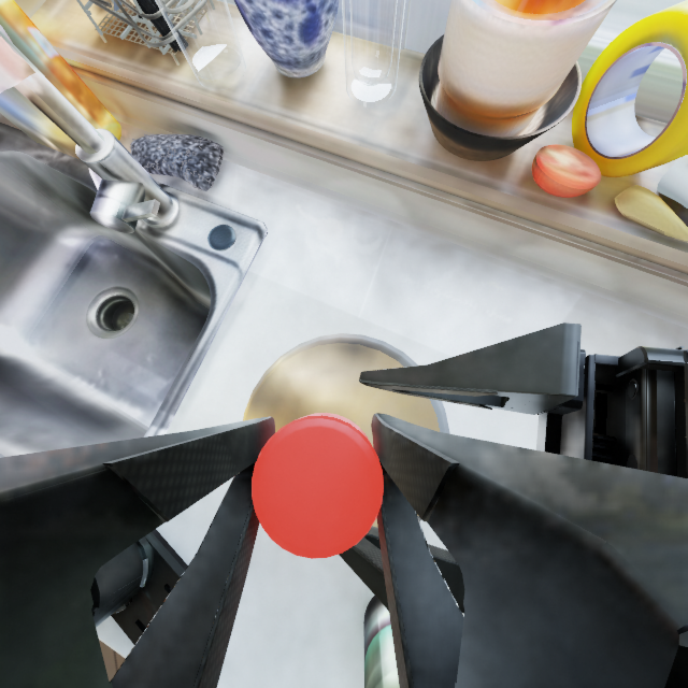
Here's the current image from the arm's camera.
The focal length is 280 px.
distance from camera to the clear drinking glass @ <210, 66>? Answer: It's roughly 326 mm from the lens.
The speckled grey scourer @ <191, 148> or point <492, 51>, farther from camera? Answer: The speckled grey scourer @ <191, 148> sits farther back.
Depth-wise, how much farther is point <332, 342> than point <506, 389>? Answer: by 86 mm
Report the depth value at the clear cylindrical container @ <373, 33>. Answer: Maybe 264 mm.
distance camera point <589, 186> Answer: Somewhere near 266 mm.
Give me the range from the camera to the red tomato @ <585, 174>. Answer: Depth: 274 mm.
Compute the norm of the vector from the speckled grey scourer @ <191, 148> to the red tomato @ <585, 174>. Answer: I'd say 481 mm.
